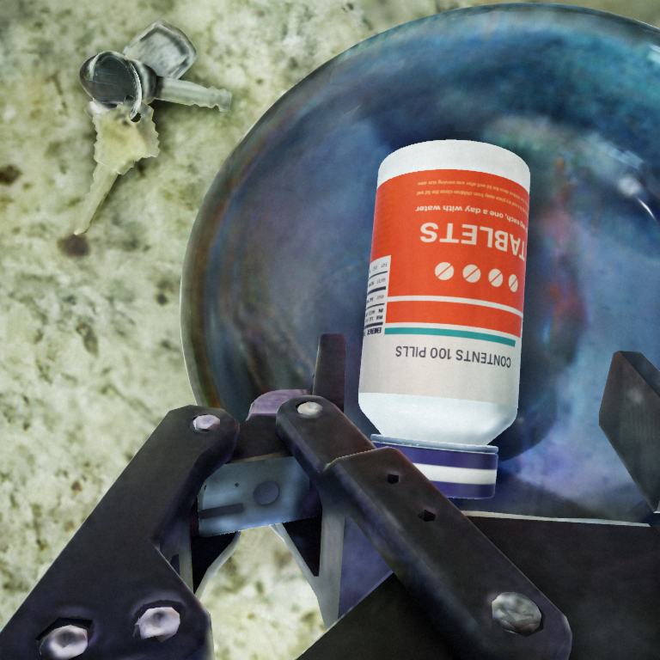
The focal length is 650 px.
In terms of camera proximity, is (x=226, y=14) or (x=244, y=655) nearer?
(x=244, y=655)

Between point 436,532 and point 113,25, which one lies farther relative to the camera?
point 113,25

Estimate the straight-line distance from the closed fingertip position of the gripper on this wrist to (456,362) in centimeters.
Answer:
1.3

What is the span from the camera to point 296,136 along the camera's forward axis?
0.692 feet

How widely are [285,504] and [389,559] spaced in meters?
0.039

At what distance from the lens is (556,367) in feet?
0.768

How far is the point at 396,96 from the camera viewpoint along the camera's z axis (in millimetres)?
222

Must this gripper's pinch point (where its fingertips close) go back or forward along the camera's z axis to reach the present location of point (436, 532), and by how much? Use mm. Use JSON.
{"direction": "back", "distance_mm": 88}

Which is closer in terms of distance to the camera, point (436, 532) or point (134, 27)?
point (436, 532)

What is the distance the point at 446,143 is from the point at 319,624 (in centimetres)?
17.2

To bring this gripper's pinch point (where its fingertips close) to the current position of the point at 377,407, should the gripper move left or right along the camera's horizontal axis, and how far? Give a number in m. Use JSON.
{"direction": "left", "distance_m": 0.023}

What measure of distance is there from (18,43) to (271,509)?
24.4 centimetres

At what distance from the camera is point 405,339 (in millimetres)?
190

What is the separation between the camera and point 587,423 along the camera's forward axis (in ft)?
0.757

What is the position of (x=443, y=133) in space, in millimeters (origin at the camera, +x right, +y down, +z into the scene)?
(42, -72, 239)

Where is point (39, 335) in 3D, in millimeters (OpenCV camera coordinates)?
(-113, 2, 254)

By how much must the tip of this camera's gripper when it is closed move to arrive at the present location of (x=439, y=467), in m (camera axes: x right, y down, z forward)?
(-0.006, 0.029, 0.014)

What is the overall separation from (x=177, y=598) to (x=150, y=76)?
0.227m

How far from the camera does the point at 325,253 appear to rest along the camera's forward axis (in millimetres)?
241

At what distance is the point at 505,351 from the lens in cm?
19.2

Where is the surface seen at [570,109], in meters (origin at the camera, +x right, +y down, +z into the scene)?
(0.083, -0.076, 0.227)

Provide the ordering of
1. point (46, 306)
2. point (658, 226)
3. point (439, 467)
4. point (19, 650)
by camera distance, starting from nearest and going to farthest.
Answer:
point (19, 650)
point (439, 467)
point (658, 226)
point (46, 306)

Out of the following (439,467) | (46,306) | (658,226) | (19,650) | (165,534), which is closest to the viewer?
(19,650)

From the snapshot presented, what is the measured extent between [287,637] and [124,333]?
12.8cm

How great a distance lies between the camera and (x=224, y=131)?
0.860ft

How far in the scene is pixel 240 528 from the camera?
0.120m

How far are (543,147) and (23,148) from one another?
20.4 cm
